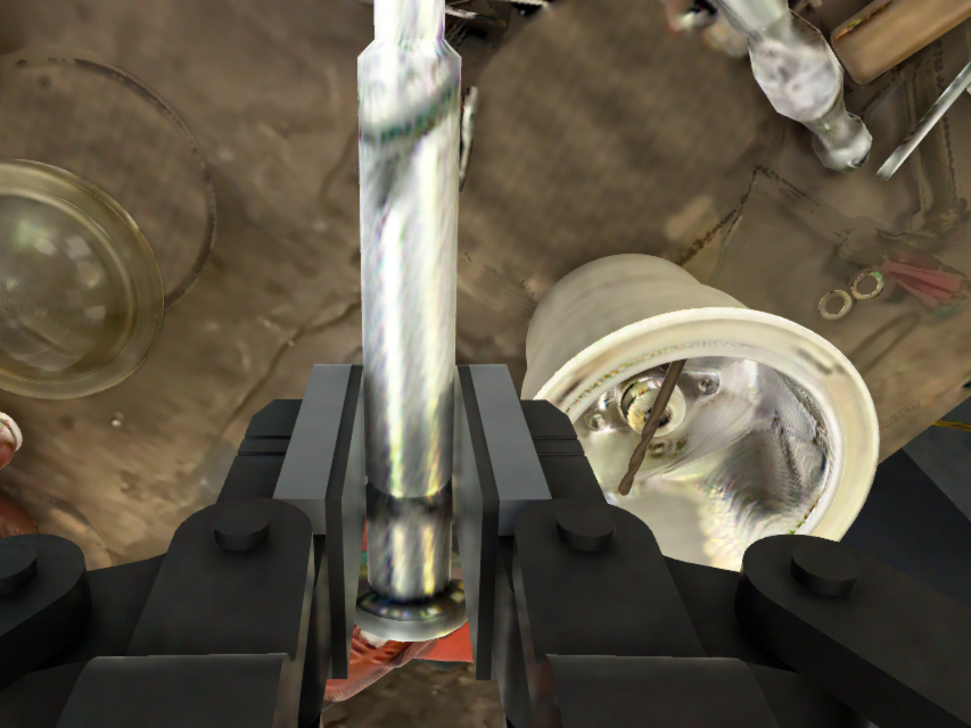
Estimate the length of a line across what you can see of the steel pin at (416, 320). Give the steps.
Physical size: about 1.2 cm
Opposite edges: (362, 320), (455, 320)
Size in pixels = 455 - 362 = 93 px
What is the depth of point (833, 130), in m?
0.316
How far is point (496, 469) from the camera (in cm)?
8.5
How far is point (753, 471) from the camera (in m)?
0.321
